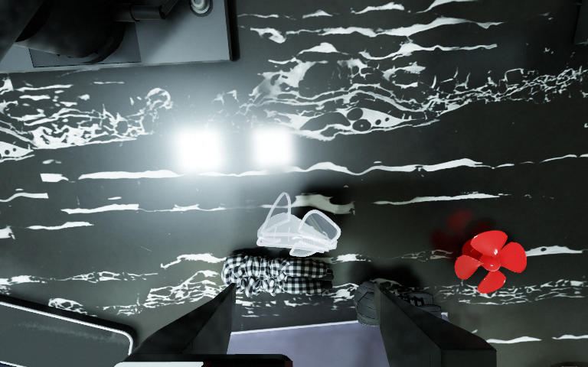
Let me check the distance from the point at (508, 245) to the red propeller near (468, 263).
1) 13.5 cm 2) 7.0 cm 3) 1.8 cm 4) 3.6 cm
4)
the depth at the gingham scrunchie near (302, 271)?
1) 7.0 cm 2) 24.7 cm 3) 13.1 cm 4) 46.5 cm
2)
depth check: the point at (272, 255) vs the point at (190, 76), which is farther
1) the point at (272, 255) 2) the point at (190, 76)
1)
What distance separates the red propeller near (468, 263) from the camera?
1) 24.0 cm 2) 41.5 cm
1)
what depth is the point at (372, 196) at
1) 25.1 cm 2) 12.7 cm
1)
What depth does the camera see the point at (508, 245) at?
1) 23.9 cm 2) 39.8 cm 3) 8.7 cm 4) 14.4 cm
1)
